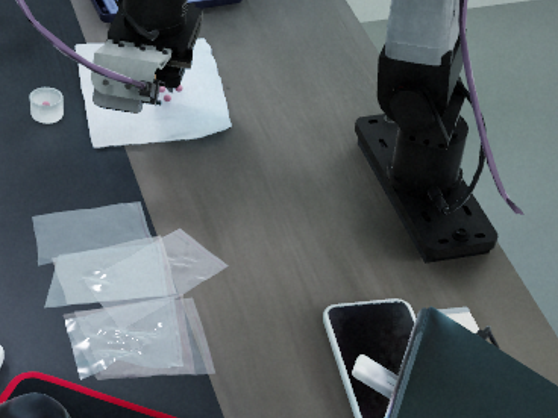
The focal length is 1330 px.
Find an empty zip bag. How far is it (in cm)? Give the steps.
Location: (84, 341)
Endpoints: (72, 348), (178, 330)
Apparent size = sqrt((178 - 72)**2 + (348 - 330)**2) = 108 px
Physical size ~ 8.8 cm
Depth = focal length * physical size / apparent size = 1330 * 8.8 / 108 = 108.4 cm
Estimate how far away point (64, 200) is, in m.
1.22
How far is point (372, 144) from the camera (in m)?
1.27
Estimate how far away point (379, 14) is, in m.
2.89
